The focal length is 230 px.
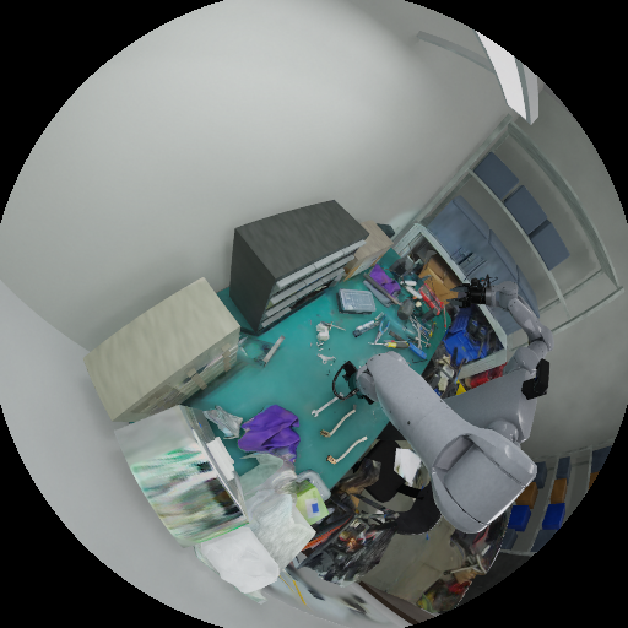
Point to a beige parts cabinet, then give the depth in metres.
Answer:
(141,350), 0.328 metres

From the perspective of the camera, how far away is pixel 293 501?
413 millimetres

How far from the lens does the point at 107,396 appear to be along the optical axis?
0.866 feet

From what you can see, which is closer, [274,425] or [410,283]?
[274,425]

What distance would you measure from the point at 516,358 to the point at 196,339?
2.918ft

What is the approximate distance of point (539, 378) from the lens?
0.320m

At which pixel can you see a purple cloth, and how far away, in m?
[271, 425], 0.586 m

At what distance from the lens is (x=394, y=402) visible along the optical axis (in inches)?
12.52

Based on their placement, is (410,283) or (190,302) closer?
(190,302)

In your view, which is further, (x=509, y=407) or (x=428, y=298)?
(x=428, y=298)

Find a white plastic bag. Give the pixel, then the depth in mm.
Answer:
[247,553], 232 mm

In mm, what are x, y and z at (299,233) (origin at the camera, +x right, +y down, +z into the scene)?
(-36, -205, 548)

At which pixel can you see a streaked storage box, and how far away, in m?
(164, 448), 0.258 m

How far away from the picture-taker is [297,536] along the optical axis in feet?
1.072

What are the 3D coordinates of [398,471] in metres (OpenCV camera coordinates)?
(0.467, 0.877, 0.977)

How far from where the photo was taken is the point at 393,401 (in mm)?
321

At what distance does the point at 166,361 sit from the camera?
0.340 metres

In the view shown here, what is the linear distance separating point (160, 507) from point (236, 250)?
0.582 meters

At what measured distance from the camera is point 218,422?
431mm

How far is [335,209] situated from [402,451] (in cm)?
125.6

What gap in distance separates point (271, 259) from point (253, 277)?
87 millimetres
